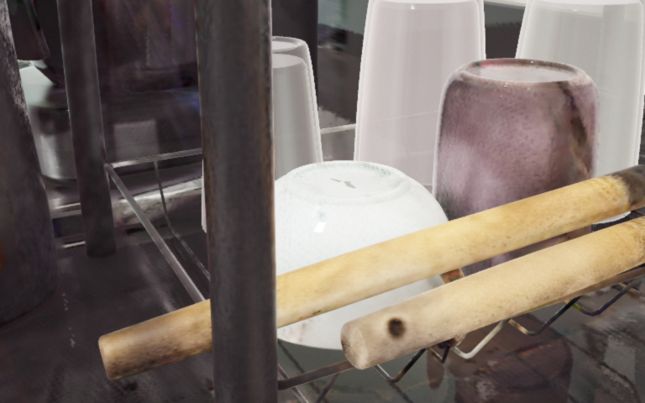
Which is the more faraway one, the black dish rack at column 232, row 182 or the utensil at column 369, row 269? The utensil
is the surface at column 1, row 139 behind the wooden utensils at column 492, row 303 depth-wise Yep
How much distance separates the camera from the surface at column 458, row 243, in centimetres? 24.1 cm
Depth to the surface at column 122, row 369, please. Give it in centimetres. 20.7 cm
